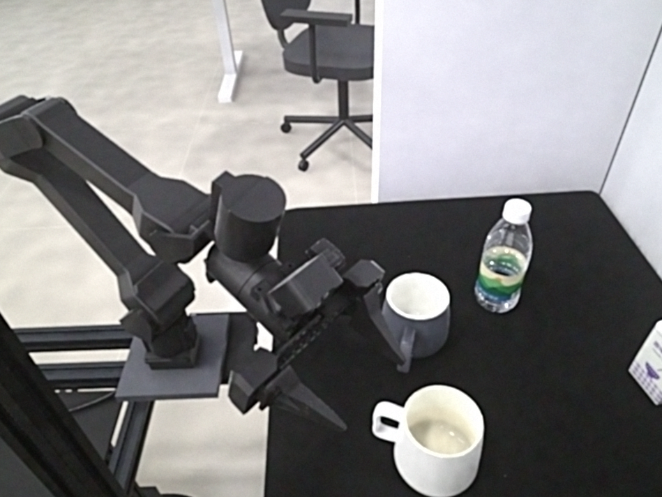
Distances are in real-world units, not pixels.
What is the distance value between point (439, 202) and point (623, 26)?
0.39 meters

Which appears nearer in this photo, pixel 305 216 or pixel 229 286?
pixel 229 286

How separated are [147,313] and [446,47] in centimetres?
58.4

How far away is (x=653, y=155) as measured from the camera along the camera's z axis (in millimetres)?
832

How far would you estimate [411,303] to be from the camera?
0.77 meters

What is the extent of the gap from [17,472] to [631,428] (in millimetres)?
781

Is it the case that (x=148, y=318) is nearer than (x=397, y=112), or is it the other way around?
(x=148, y=318)

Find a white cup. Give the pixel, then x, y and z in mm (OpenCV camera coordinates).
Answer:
[434, 427], at (125, 217, 643)

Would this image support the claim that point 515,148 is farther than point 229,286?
Yes

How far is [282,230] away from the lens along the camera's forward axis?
0.94 metres

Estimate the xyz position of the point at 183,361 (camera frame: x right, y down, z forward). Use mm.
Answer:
(-205, 157, 728)

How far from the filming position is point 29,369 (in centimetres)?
33.6

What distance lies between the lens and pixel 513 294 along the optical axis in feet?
2.47

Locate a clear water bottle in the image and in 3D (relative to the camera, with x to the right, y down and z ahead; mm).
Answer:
[510, 256], at (237, 11, 702)

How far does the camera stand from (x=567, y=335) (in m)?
0.75

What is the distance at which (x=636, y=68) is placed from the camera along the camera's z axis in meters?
0.84

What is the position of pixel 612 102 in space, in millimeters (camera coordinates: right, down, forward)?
(465, -240, 879)

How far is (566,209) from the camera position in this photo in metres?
0.95

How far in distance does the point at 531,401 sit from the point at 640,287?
287 mm
